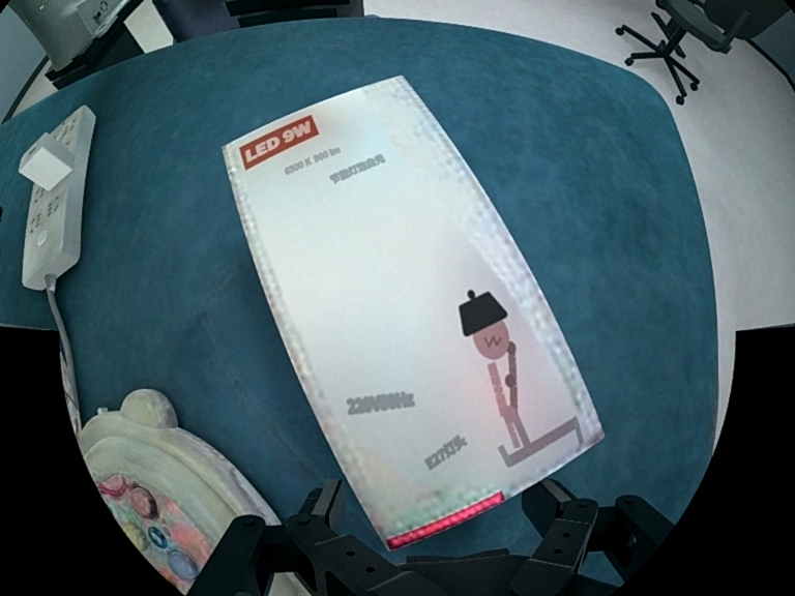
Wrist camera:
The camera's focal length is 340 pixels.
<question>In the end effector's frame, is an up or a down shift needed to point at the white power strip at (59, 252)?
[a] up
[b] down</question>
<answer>[a]</answer>
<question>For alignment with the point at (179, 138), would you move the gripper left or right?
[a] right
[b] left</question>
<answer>[b]</answer>
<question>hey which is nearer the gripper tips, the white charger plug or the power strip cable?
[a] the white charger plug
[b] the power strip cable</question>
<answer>[b]</answer>
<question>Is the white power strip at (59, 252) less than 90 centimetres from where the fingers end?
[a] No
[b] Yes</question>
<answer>[b]</answer>
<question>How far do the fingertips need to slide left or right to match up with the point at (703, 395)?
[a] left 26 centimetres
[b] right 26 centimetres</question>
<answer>[b]</answer>
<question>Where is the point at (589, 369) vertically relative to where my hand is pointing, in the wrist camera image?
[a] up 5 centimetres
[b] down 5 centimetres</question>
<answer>[a]</answer>
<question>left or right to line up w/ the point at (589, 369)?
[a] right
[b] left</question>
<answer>[a]</answer>
